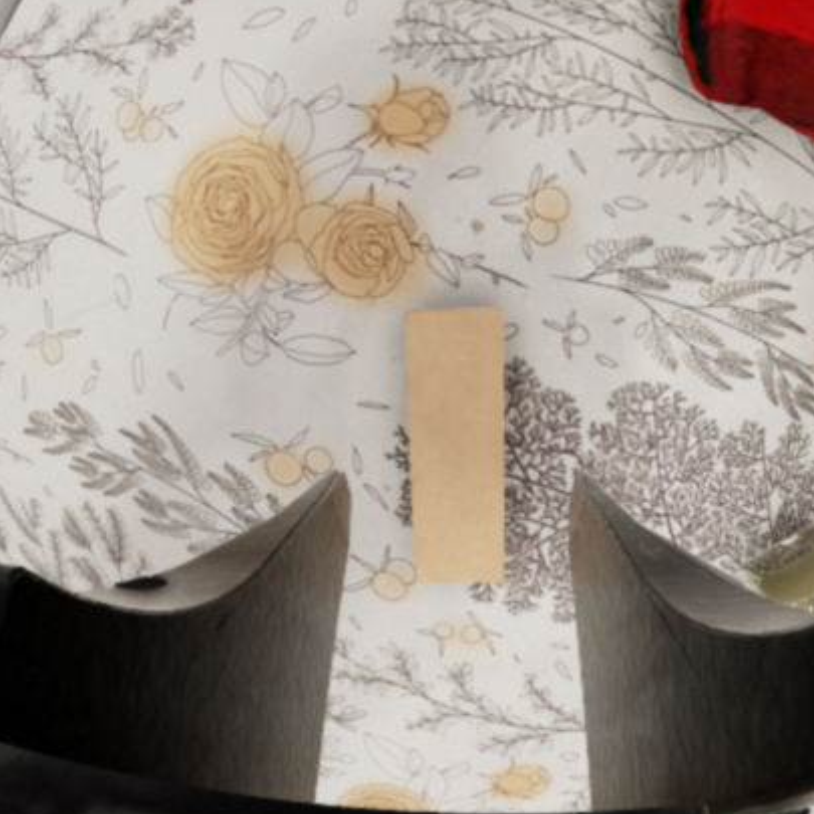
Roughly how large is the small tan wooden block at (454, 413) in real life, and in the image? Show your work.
Actual size ≈ 7.5 cm
Opposite edges: (454, 307), (454, 582)
Apparent size = 582 - 307 = 275 px
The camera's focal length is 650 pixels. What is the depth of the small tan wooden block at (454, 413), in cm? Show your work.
Distance = focal length × actual size / apparent size = 650 × 7.5 / 275 = 17.7 cm
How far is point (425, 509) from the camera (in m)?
0.175
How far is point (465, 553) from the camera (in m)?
0.178
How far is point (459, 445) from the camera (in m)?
0.170
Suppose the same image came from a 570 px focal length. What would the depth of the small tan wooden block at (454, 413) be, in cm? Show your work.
Distance = focal length × actual size / apparent size = 570 × 7.5 / 275 = 15.5 cm
